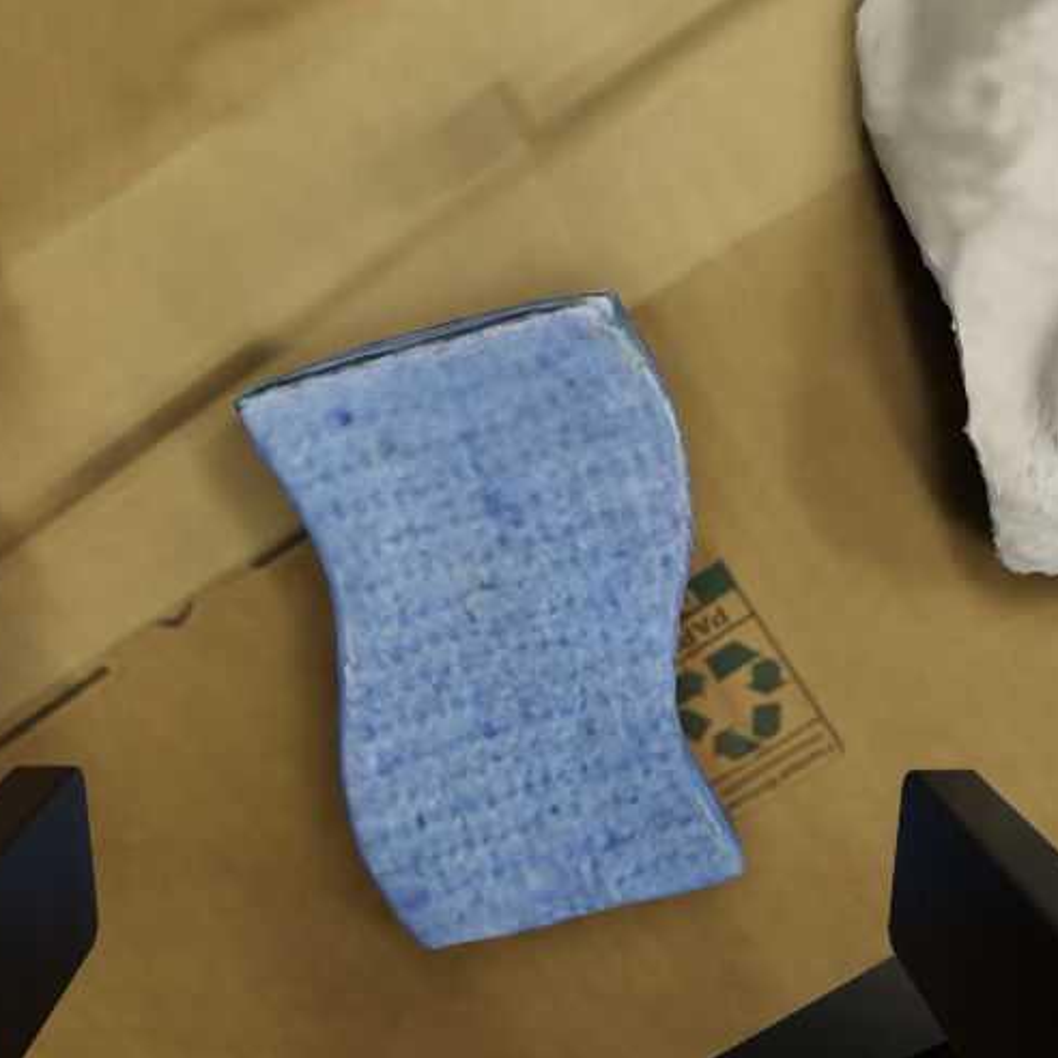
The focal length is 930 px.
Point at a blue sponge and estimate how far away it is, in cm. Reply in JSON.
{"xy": [553, 433], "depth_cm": 15.2}
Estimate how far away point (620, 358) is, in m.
0.15
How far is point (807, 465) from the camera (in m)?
0.17
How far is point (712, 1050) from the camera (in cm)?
20.4
